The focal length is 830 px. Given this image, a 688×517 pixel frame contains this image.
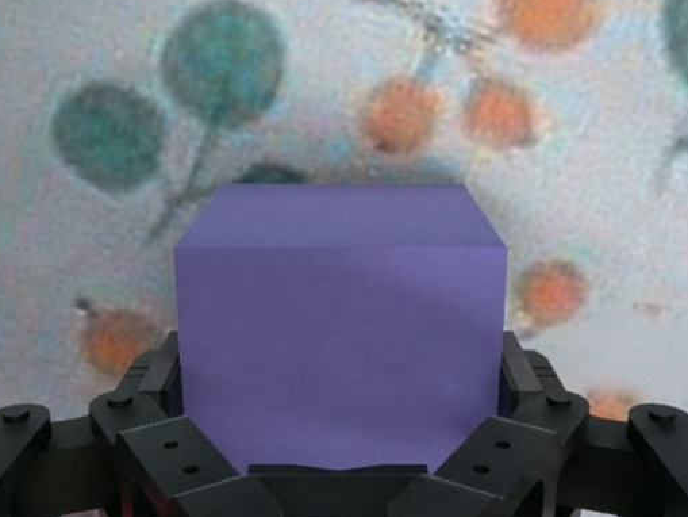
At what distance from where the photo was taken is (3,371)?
0.260 meters

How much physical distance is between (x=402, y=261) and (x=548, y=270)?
0.288 feet

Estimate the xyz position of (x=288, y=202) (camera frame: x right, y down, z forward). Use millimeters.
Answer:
(-14, -15, 218)

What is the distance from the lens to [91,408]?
0.162 meters

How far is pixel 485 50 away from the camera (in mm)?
232

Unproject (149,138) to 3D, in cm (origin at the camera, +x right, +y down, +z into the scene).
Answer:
(-5.6, -3.4, 24.0)

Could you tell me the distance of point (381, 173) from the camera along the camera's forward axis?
0.794ft

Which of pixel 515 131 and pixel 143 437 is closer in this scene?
pixel 143 437

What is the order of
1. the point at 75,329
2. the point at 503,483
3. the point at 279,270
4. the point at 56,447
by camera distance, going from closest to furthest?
the point at 503,483 → the point at 56,447 → the point at 279,270 → the point at 75,329

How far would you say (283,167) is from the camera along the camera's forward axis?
242mm

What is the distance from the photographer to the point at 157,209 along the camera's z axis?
245mm

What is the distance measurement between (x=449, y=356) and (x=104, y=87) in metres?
0.126

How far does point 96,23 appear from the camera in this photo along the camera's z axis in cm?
23.1

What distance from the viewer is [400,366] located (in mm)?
184

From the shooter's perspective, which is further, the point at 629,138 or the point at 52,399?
the point at 52,399

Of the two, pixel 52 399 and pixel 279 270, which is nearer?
pixel 279 270

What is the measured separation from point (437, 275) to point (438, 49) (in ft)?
0.271

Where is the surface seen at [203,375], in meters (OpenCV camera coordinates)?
(-0.031, 0.026, 0.185)

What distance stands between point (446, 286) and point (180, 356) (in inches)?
2.37

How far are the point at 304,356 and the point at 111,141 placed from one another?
9.8 centimetres

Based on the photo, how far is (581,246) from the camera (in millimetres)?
248

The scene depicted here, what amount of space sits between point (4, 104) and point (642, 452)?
19.0 centimetres

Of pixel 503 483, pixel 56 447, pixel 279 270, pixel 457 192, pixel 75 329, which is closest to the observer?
pixel 503 483
